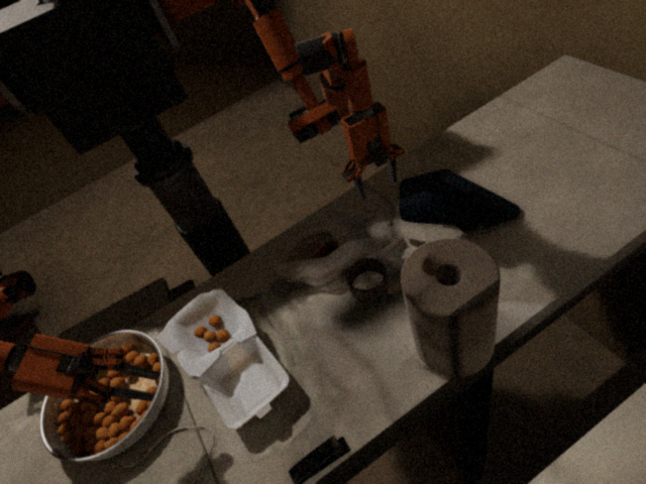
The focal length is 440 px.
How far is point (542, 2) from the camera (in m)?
1.27
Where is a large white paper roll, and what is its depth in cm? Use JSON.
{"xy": [439, 287], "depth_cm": 66.2}
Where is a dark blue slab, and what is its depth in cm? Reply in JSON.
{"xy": [441, 197], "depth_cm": 105.5}
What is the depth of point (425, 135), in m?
2.24
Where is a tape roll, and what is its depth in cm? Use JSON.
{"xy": [379, 268], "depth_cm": 95.8}
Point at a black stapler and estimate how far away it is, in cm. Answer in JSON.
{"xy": [303, 467], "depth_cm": 73.0}
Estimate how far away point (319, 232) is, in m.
1.08
